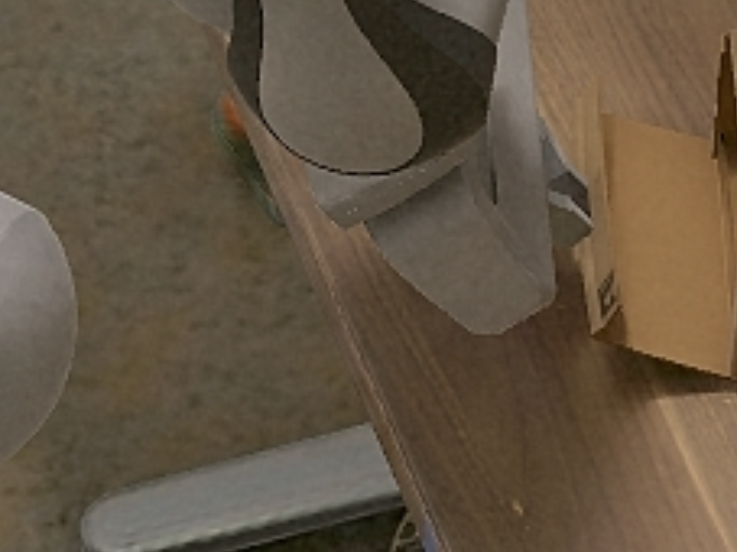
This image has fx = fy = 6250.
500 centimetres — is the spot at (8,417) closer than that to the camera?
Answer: Yep.
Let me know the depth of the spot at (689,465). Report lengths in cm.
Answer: 254 centimetres.
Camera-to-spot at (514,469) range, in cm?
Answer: 254 centimetres.
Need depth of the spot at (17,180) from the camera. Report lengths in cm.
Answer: 394 centimetres.
